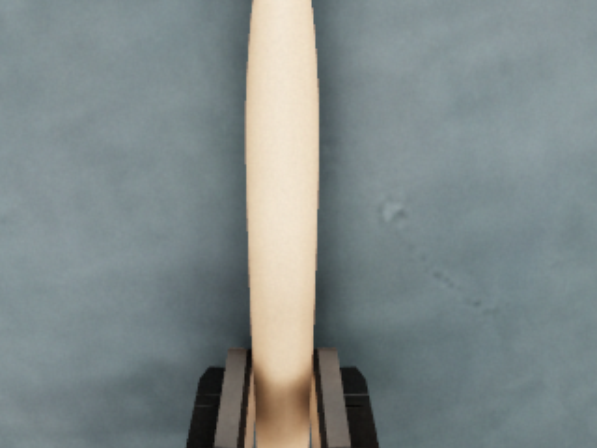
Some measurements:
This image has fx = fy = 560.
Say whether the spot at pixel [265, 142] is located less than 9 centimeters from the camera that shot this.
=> no
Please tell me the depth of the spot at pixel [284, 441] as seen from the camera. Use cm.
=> Roughly 14.9 centimeters.
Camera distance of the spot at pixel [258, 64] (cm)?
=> Around 10.5 centimeters.
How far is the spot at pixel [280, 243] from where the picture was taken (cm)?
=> I'd estimate 12.0 centimeters.
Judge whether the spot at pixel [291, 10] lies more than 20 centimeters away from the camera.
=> no
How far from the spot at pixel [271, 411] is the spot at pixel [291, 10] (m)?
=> Straight line: 0.101 meters.
